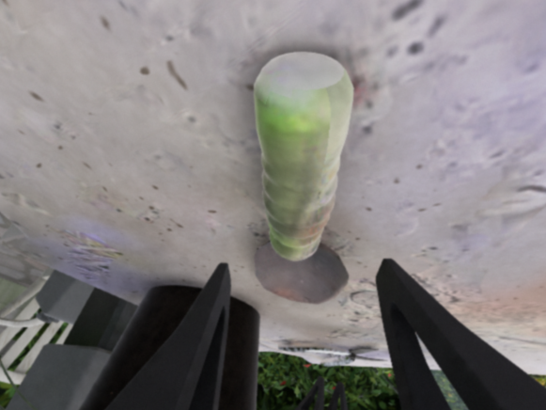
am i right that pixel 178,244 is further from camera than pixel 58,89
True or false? true
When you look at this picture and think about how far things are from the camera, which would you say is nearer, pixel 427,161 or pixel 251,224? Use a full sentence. Between pixel 427,161 and pixel 251,224, the lens is nearest to pixel 427,161.
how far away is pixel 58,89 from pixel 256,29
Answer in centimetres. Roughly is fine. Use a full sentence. Taking depth into account, pixel 256,29 and pixel 58,89 are 10 centimeters apart.
